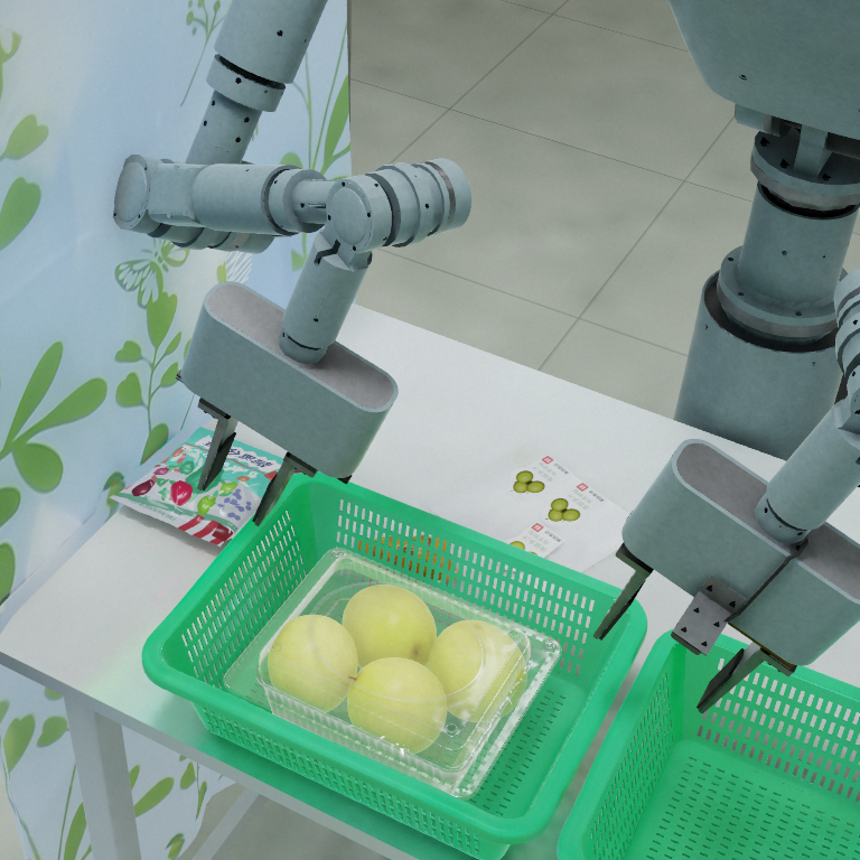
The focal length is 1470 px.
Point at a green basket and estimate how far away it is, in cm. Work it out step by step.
Position in the image: (315, 540)
Edge pixels: (211, 563), (590, 743)
Size in pixels = √((590 - 211)² + (743 - 563)²) = 420 px
Physical size ≈ 34.7 cm
Distance = focal length × physical size / size in pixels = 1470 × 34.7 / 420 = 121.5 cm
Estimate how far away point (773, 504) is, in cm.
91.4
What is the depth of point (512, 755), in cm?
121.7
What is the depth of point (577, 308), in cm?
293.7
